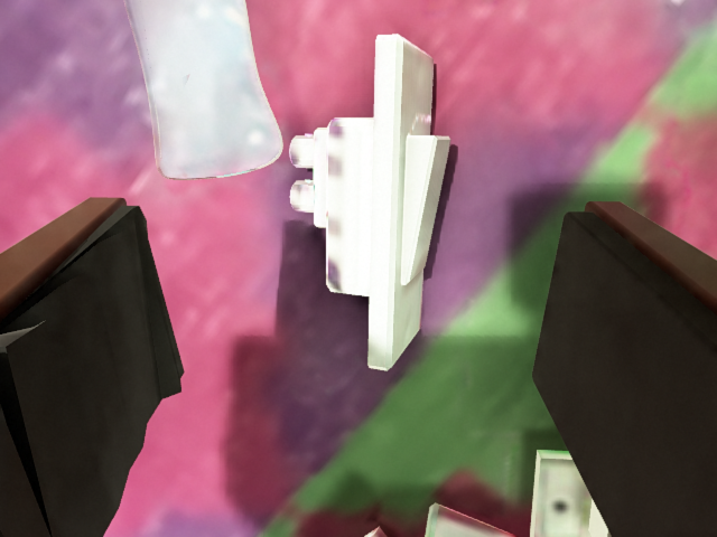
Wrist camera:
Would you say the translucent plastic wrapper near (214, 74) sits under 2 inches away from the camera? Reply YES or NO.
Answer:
NO
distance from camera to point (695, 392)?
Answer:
4.0 centimeters
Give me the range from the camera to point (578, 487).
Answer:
11.7 centimeters
